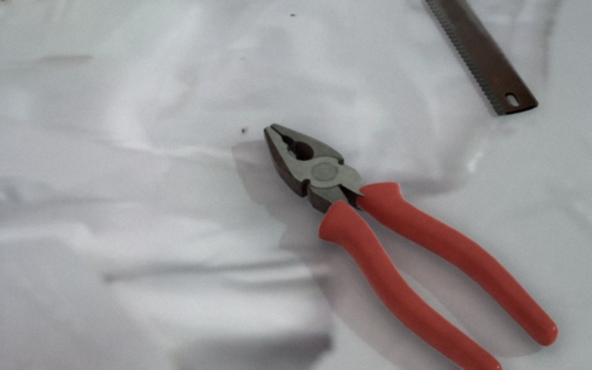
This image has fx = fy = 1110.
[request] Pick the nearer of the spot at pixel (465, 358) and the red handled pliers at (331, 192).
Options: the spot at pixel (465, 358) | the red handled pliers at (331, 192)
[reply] the spot at pixel (465, 358)
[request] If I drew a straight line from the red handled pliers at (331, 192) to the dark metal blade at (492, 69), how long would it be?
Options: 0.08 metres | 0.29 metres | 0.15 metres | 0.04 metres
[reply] 0.15 metres
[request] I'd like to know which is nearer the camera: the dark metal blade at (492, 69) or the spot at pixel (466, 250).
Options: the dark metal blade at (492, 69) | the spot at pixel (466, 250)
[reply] the spot at pixel (466, 250)
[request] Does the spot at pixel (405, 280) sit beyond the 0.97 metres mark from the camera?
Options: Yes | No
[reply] No
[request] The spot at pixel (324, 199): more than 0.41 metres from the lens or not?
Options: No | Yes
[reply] Yes
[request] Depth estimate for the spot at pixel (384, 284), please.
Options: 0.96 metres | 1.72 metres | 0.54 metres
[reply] 0.54 metres
